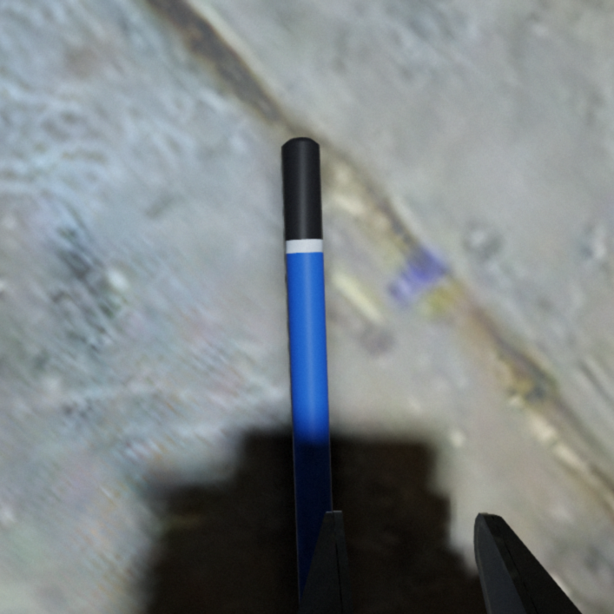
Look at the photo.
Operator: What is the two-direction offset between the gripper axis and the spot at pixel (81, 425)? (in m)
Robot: Left by 0.06 meters, down by 0.02 meters.
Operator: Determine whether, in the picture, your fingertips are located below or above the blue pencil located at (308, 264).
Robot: Below.
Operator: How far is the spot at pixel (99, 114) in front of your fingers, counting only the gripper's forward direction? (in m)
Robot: 0.07 meters.
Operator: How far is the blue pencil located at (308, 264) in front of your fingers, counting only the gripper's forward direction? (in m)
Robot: 0.05 meters.
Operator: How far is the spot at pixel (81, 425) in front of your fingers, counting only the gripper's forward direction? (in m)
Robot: 0.05 meters.
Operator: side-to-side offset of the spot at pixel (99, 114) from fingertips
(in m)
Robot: Left by 0.06 meters.
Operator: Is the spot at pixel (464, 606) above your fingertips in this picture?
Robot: No.
